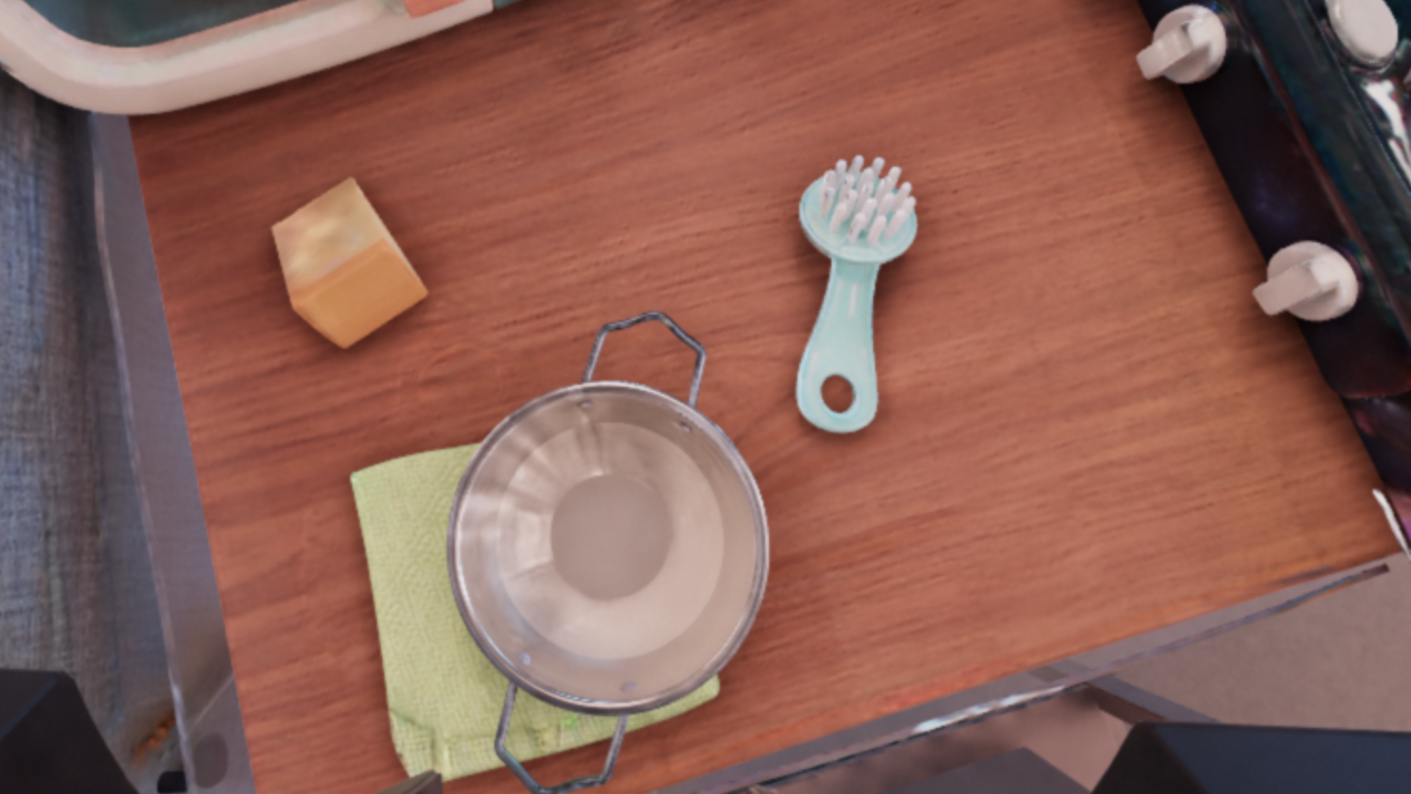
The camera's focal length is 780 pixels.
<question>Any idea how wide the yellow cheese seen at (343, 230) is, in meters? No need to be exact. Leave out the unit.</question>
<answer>0.04</answer>
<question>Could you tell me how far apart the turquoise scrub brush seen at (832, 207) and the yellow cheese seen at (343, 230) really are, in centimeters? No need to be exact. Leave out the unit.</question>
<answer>18</answer>
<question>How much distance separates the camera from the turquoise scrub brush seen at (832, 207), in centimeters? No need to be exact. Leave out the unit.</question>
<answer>28</answer>
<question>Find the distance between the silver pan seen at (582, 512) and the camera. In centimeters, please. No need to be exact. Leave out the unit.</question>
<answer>27</answer>
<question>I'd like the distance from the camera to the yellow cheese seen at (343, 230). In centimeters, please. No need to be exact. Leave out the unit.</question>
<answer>28</answer>
